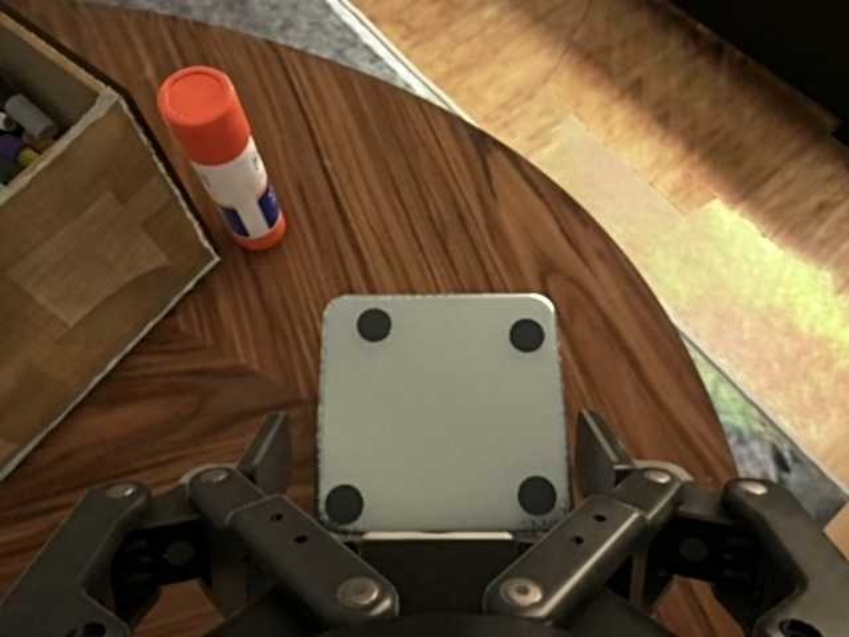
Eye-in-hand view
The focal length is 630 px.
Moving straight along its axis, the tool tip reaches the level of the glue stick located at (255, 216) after 10.5 cm.
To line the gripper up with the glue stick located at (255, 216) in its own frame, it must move 5.5 cm up.
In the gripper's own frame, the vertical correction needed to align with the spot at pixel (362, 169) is 7.5 cm up.
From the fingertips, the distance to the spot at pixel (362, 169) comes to 17.8 cm.
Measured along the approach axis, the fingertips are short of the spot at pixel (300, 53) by 20.5 cm.
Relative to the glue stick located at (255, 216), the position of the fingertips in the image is lower.
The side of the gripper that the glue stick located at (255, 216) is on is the left.
